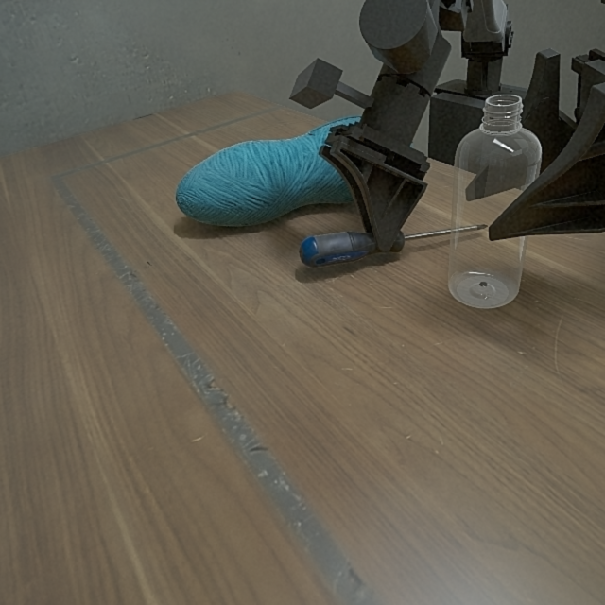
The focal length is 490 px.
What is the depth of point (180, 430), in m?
0.387
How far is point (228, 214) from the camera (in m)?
0.604
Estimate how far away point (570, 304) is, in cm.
44.8
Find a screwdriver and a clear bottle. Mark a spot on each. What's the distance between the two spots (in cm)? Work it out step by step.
Screwdriver: at (321, 252), depth ≈ 50.5 cm
Clear bottle: at (495, 146), depth ≈ 35.1 cm
Offset across the image ≈ 13.2 cm
Depth offset = 50.5 - 35.1 = 15.4 cm
Total distance = √(offset across the image² + depth offset²) = √(13.2² + 15.4²) = 20.3 cm
